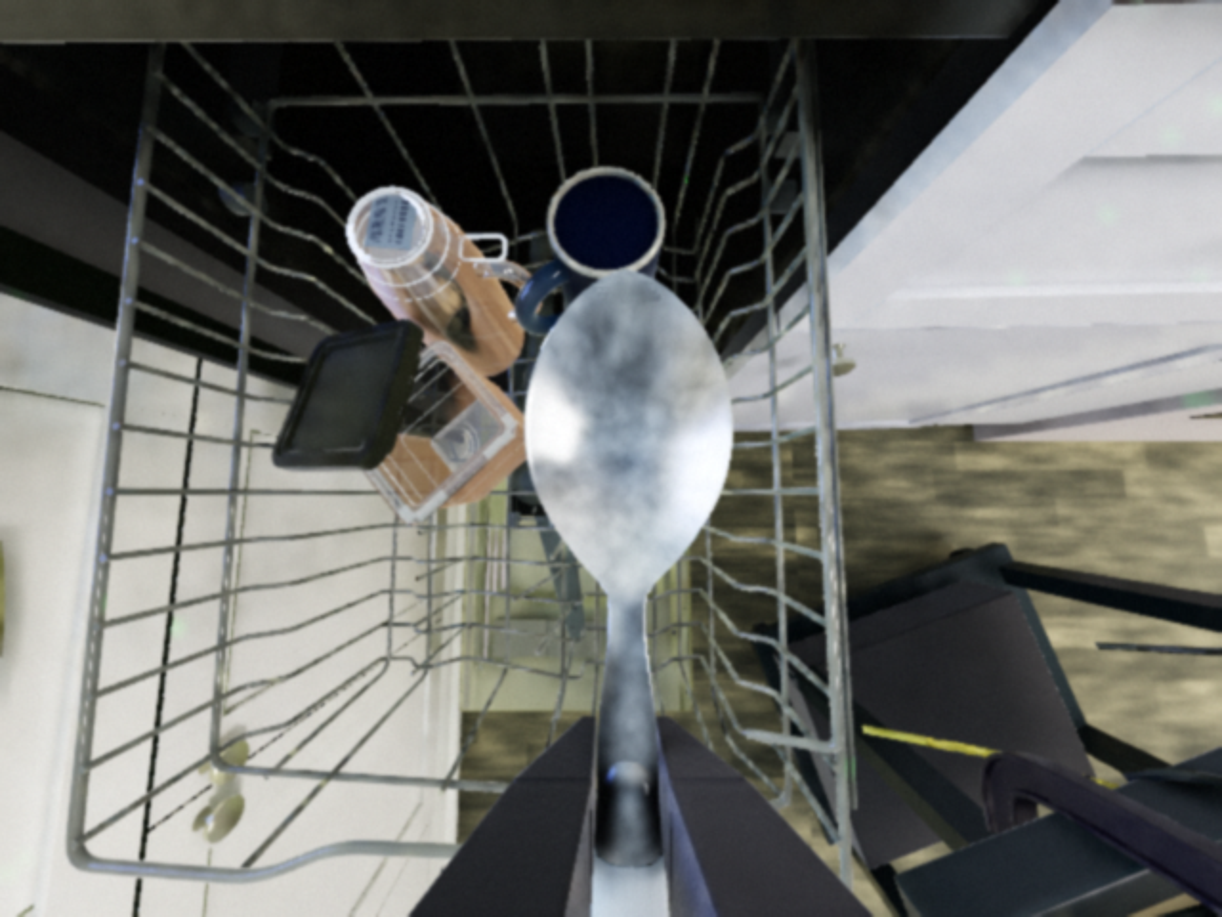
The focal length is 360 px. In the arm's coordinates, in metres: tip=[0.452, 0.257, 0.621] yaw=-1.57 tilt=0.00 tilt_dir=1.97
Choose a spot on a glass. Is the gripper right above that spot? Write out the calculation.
Glass: pixel (396, 239)
Going straight down, the gripper lands at: (613, 524)
Gap right in the picture ≈ -0.123 m
Gap up in the picture ≈ 0.198 m
Picture right, in the arm's axes = (cos(yaw), sin(yaw)) = (cos(-1.57), sin(-1.57)) = (0.001, -1.000)
Picture up, in the arm's axes = (-sin(yaw), cos(yaw)) = (1.000, 0.001)
Move = gap right × picture right + gap up × picture up = -0.123 × (0.001, -1.000) + 0.198 × (1.000, 0.001) = (0.198, 0.123) m
Goal = tip + move = (0.452, 0.257) + (0.198, 0.123) = (0.650, 0.380) m
Length of the move = √(0.198² + 0.123²) = 0.233 m
Lined up (within 0.02 m)? 0.233 ≥ 0.02, so no
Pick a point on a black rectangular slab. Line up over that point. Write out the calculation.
Black rectangular slab: pixel (369, 371)
Going straight down, the gripper lands at: (613, 524)
Gap right in the picture ≈ -0.158 m
Gap up in the picture ≈ 0.135 m
Picture right, in the arm's axes = (cos(yaw), sin(yaw)) = (cos(-1.57), sin(-1.57)) = (0.001, -1.000)
Picture up, in the arm's axes = (-sin(yaw), cos(yaw)) = (1.000, 0.001)
Move = gap right × picture right + gap up × picture up = -0.158 × (0.001, -1.000) + 0.135 × (1.000, 0.001) = (0.135, 0.158) m
Goal = tip + move = (0.452, 0.257) + (0.135, 0.158) = (0.587, 0.415) m
Length of the move = √(0.135² + 0.158²) = 0.208 m
Lined up before moving (within 0.02 m)? 0.208 ≥ 0.02, so no
